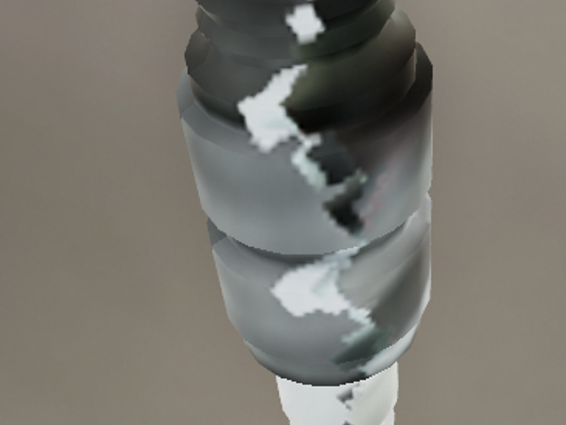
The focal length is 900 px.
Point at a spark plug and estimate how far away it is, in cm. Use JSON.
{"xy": [304, 194], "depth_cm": 6.0}
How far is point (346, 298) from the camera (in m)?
0.068
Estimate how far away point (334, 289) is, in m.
0.067
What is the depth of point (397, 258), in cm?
6.9
